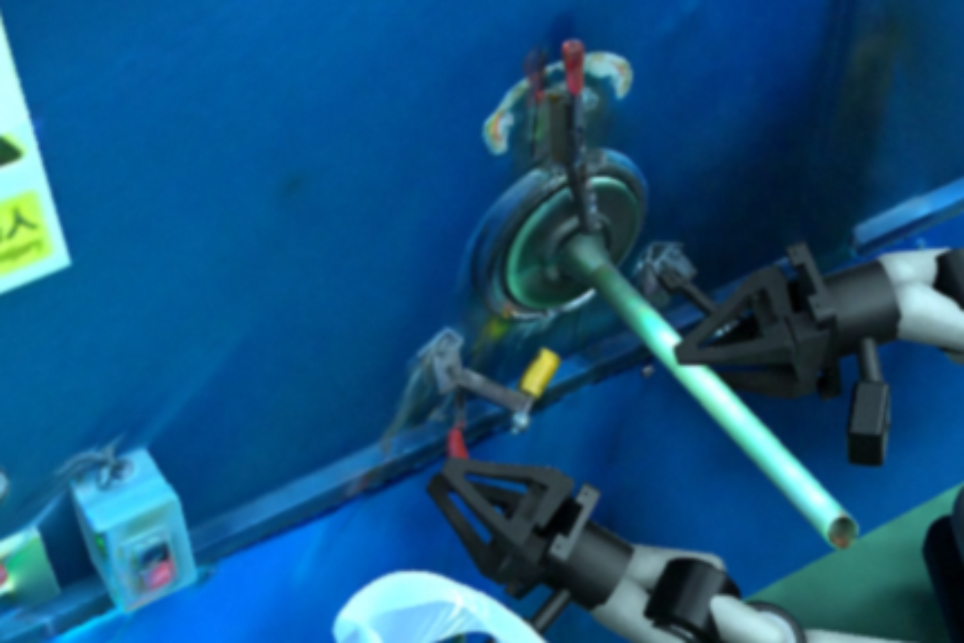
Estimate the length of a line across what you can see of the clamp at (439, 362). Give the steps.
Actual size ≈ 4.7 cm
Endpoints: (438, 393), (441, 329)
Size in pixels = sqrt((441 - 438)^2 + (393 - 329)^2) = 64 px
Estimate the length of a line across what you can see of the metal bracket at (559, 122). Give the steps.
Actual size ≈ 5.3 cm
Endpoints: (559, 83), (559, 163)
Size in pixels = 163 - 83 = 80 px
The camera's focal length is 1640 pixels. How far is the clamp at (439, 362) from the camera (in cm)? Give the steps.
Distance from the camera = focal length * actual size / size in pixels = 1640 * 4.7 / 64 = 120.4 cm
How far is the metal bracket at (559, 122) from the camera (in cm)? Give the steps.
Distance from the camera = focal length * actual size / size in pixels = 1640 * 5.3 / 80 = 108.7 cm
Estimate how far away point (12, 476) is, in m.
1.06
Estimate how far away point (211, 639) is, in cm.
126.4
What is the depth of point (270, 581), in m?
1.25
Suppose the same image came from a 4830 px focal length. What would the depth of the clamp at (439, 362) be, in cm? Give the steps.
Distance from the camera = focal length * actual size / size in pixels = 4830 * 4.7 / 64 = 354.7 cm
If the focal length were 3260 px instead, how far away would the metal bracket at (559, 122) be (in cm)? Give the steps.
Distance from the camera = focal length * actual size / size in pixels = 3260 * 5.3 / 80 = 216.0 cm
